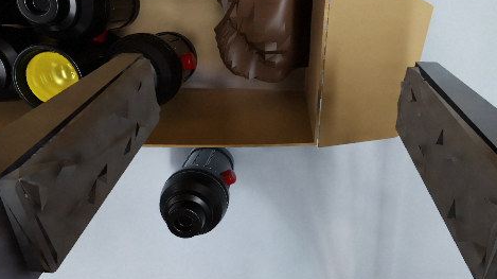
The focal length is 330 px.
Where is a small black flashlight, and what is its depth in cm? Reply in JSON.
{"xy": [191, 207], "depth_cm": 17.6}
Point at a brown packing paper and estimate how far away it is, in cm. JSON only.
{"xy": [272, 21], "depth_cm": 17.9}
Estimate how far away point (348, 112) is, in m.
0.14
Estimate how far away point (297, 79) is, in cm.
22.1
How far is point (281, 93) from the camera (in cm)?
21.3
